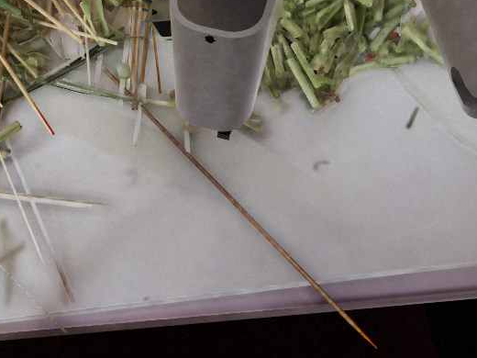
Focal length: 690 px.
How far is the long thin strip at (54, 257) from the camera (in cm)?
49.2
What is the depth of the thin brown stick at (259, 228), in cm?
49.8
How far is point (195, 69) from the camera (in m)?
0.343
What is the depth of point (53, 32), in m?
0.570
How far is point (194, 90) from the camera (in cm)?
36.0
